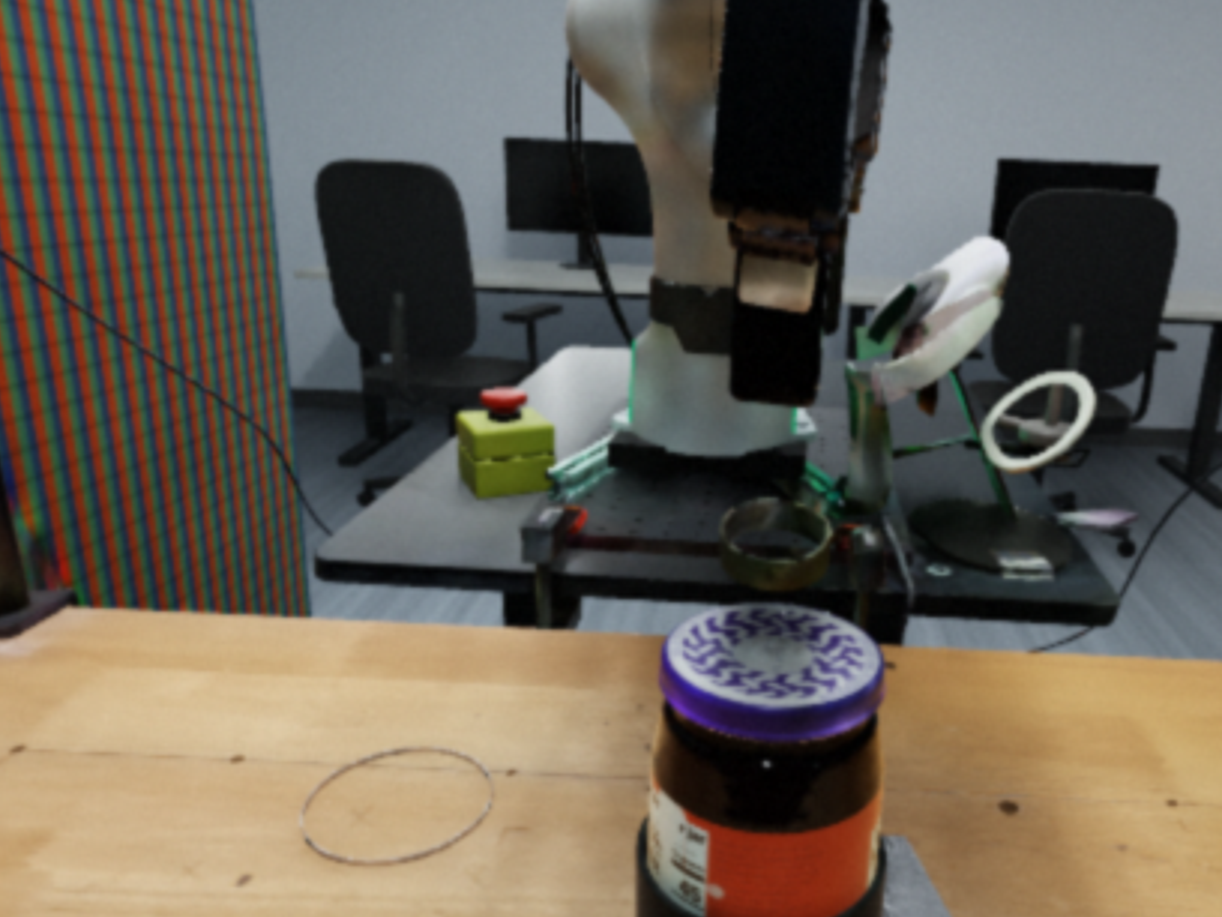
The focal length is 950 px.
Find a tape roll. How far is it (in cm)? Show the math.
Pixel: (789, 510)
Opposite edges: (722, 520), (826, 569)
Span in the image = sqrt((826 - 722)^2 + (569 - 520)^2) = 115 px
Physical span ≈ 8.6 cm
Distance = focal length * physical span / span in the image = 950 * 8.6 / 115 = 71.0 cm
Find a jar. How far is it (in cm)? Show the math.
Pixel: (732, 819)
Opposite edges: (650, 811), (879, 824)
Span in the image = sqrt((879 - 650)^2 + (824 - 811)^2) = 229 px
Physical span ≈ 6.7 cm
Distance = focal length * physical span / span in the image = 950 * 6.7 / 229 = 27.8 cm
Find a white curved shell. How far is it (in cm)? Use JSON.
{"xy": [941, 301], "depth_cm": 68.9}
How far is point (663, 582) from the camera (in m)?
0.691
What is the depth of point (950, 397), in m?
1.303
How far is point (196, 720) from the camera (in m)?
0.472
